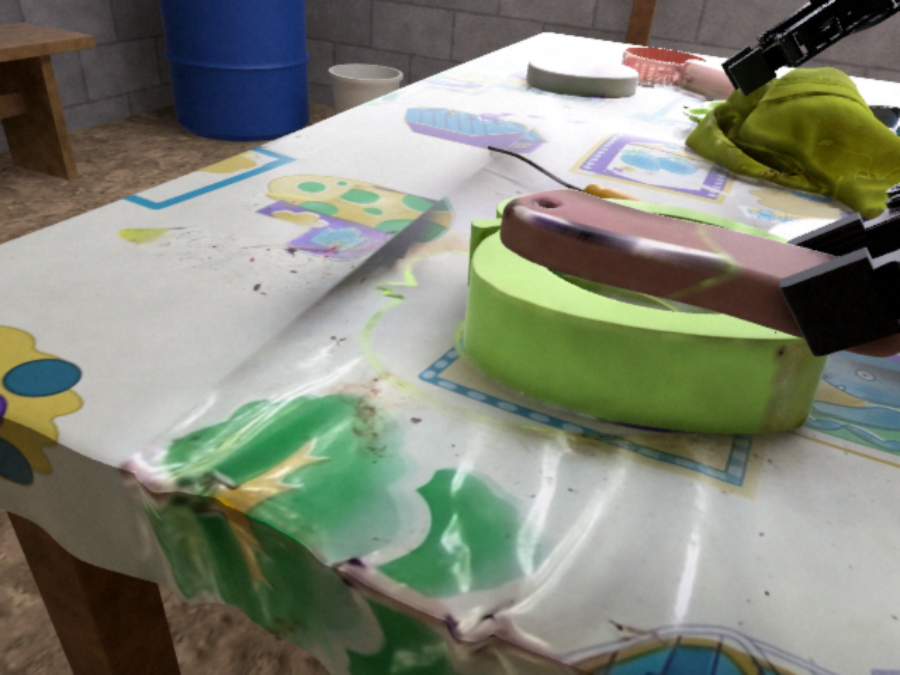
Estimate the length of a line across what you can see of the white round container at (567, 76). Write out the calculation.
Physical size: about 12.3 cm
Opposite edges: (527, 73), (636, 82)
Size in the image = sqrt((636 - 527)^2 + (82 - 73)^2) = 109 px
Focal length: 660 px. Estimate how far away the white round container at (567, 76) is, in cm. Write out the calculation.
Distance = focal length * physical size / size in the image = 660 * 12.3 / 109 = 74.5 cm
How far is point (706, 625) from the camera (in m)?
0.178
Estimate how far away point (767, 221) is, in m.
0.468
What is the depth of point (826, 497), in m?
0.229
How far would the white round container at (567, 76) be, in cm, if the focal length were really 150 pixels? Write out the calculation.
Distance = focal length * physical size / size in the image = 150 * 12.3 / 109 = 16.9 cm
